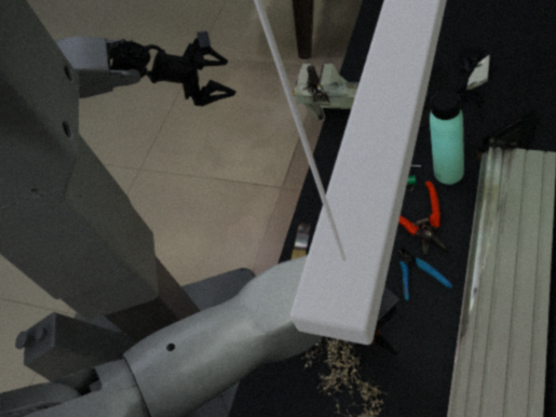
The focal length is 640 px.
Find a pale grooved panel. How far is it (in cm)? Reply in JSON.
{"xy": [516, 233], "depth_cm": 116.7}
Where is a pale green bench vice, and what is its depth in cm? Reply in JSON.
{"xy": [343, 97], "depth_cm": 139.6}
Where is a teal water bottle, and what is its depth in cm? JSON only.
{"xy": [450, 135], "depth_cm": 115.5}
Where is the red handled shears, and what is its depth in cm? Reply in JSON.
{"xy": [434, 218], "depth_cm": 122.7}
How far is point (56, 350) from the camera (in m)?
1.417
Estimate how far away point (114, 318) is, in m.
1.340
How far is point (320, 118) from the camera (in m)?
1.498
